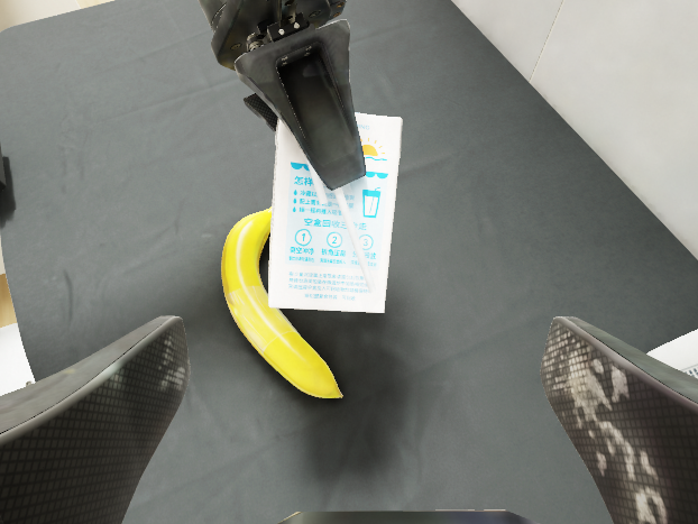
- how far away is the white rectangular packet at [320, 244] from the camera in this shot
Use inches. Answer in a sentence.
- The camera is 9.1 inches from the white rectangular packet at [320, 244].
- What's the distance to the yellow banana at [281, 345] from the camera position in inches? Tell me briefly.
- Close to 13.3 inches.
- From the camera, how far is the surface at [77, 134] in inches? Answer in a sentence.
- It's about 19.5 inches away.
